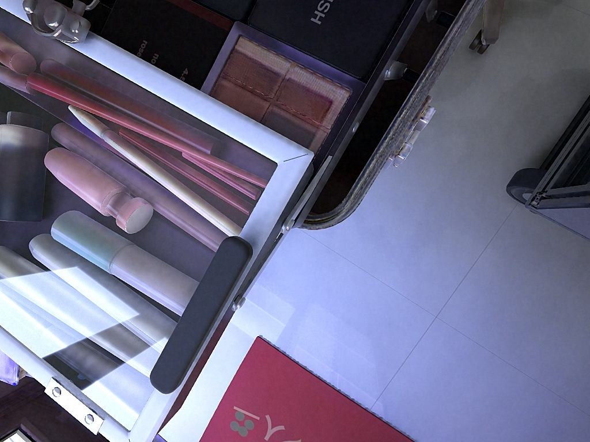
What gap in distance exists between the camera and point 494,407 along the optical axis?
2.375ft

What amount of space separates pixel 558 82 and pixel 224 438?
1.308 meters

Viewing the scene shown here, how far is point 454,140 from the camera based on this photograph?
733mm

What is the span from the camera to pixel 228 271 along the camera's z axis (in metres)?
0.103

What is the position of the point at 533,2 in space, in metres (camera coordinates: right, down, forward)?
(0.580, -0.531, 0.695)

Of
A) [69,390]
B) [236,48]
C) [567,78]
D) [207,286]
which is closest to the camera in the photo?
[207,286]

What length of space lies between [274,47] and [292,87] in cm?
2.4

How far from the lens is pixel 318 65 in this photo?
0.491 ft

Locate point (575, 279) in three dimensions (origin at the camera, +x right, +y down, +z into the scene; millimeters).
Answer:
(673, 140, 687)

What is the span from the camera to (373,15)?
146 mm

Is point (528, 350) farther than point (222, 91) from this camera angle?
Yes

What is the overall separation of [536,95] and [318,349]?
33.67 inches

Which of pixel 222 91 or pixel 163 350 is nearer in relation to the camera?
pixel 163 350

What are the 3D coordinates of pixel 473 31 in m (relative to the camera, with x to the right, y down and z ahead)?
(0.450, -0.477, 0.721)

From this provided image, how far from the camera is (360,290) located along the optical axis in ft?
2.568

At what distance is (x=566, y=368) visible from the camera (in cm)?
69.3

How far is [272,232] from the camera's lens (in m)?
0.131

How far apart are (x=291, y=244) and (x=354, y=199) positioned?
654 mm

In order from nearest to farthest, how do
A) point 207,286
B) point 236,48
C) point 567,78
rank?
point 207,286 → point 236,48 → point 567,78

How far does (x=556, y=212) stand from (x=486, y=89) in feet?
1.448

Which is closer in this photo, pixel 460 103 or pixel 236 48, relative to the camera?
pixel 236 48

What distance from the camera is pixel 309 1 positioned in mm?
151

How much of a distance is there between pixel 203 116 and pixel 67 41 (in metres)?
0.072
